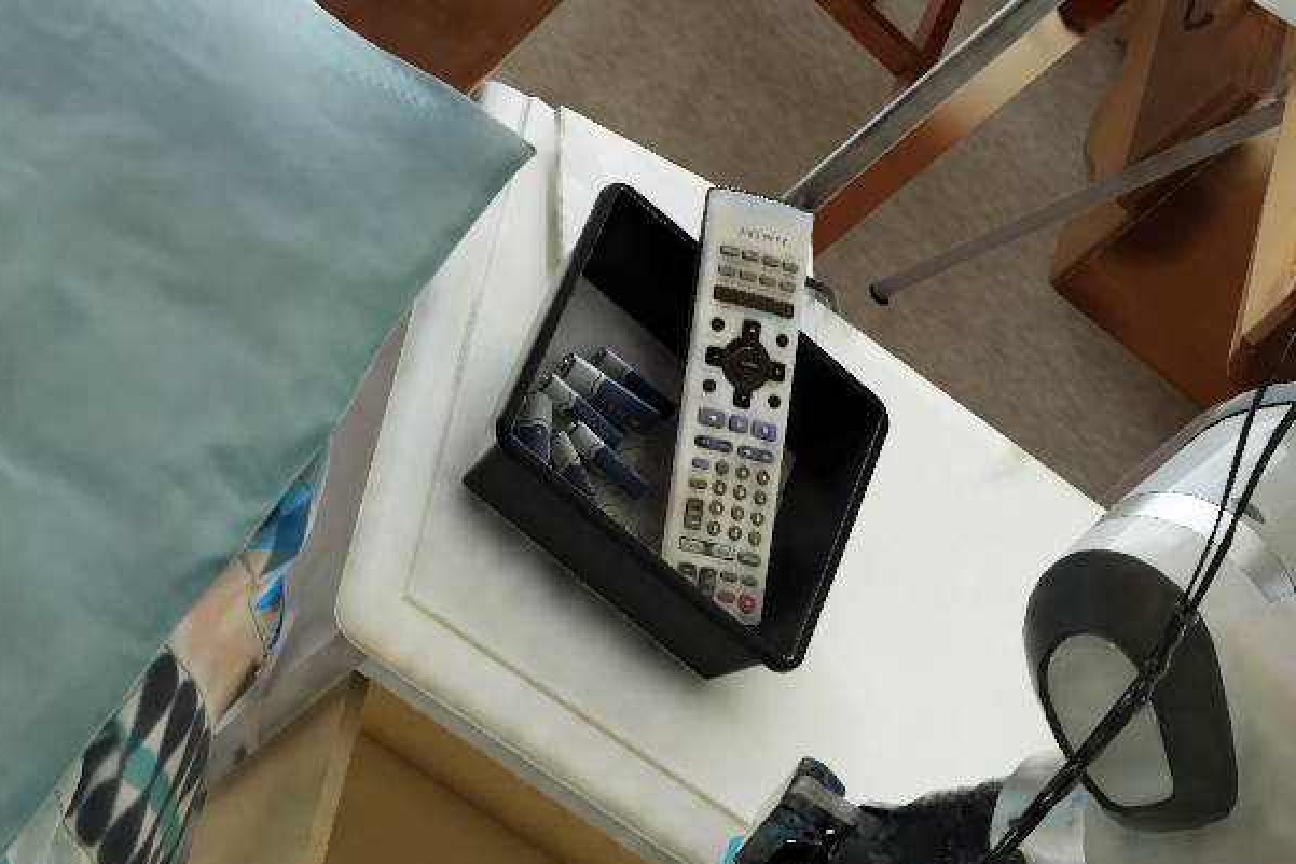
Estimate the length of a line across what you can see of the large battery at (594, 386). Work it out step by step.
True size ≈ 5.1 cm
Edge pixels: (558, 362), (653, 426)
Size in pixels = sqrt((653 - 558)^2 + (426 - 362)^2) = 115 px
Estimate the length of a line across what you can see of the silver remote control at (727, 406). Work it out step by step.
True size ≈ 5.0 cm
Edge pixels: (677, 400), (786, 415)
Size in pixels = sqrt((786 - 677)^2 + (415 - 400)^2) = 110 px
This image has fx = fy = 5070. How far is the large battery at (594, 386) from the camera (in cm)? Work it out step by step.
Depth = focal length * true size / size in pixels = 5070 * 5.1 / 115 = 224.8 cm
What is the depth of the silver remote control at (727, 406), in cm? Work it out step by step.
Depth = focal length * true size / size in pixels = 5070 * 5.0 / 110 = 230.5 cm
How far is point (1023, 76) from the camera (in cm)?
327.0
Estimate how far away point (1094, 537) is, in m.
1.85
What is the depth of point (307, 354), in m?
2.07
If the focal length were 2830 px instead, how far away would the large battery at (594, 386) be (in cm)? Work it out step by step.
Depth = focal length * true size / size in pixels = 2830 * 5.1 / 115 = 125.5 cm
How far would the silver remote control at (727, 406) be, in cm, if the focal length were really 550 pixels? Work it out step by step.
Depth = focal length * true size / size in pixels = 550 * 5.0 / 110 = 25.0 cm
